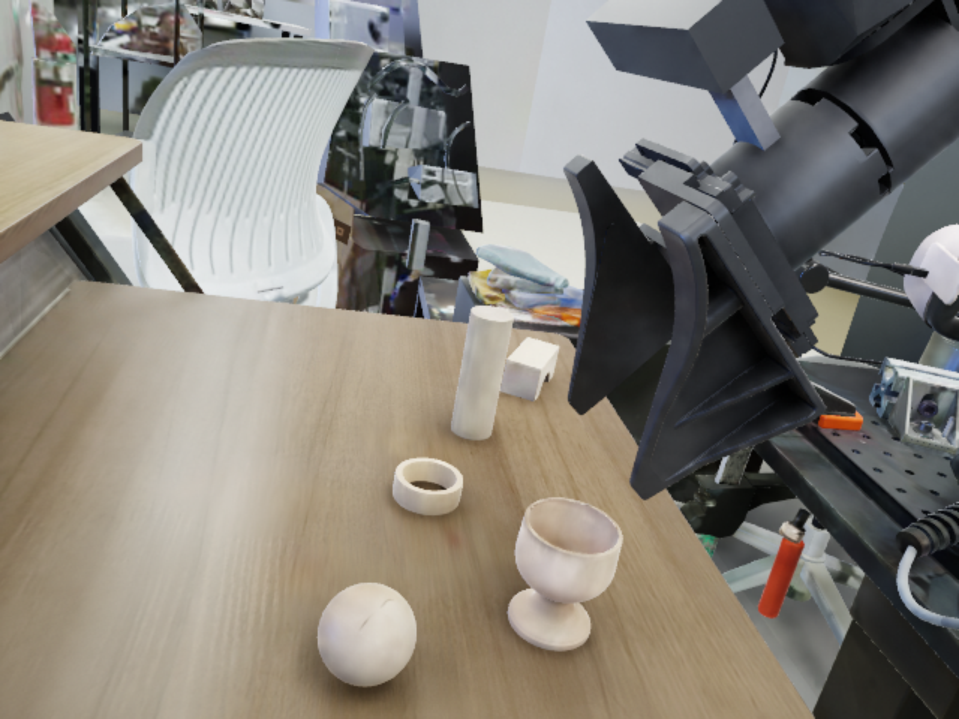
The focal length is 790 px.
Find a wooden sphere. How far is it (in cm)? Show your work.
Position in the image: (361, 640)
Edge pixels: (367, 583), (367, 685)
Apparent span = 685 - 583 = 102 px
Actual span ~ 4.0 cm
Distance from the camera = focal length * actual span / apparent span = 790 * 4.0 / 102 = 31.0 cm
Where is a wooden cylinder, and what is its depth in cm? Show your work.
Position in the image: (484, 366)
Edge pixels: (469, 440), (493, 307)
Apparent span = sqrt((493 - 469)**2 + (440 - 307)**2) = 135 px
Actual span ~ 9.4 cm
Distance from the camera = focal length * actual span / apparent span = 790 * 9.4 / 135 = 55.0 cm
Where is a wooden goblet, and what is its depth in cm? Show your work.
Position in the image: (546, 617)
Edge pixels: (543, 648), (579, 501)
Apparent span = sqrt((579 - 543)**2 + (648 - 501)**2) = 151 px
Actual span ~ 7.1 cm
Distance from the camera = focal length * actual span / apparent span = 790 * 7.1 / 151 = 37.1 cm
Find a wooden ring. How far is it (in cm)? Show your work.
Position in the image: (423, 468)
Edge pixels: (392, 486), (463, 486)
Apparent span = 463 - 392 = 71 px
Actual span ~ 4.1 cm
Distance from the camera = focal length * actual span / apparent span = 790 * 4.1 / 71 = 45.6 cm
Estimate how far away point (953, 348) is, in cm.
71.9
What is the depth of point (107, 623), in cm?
34.2
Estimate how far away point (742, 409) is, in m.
0.318
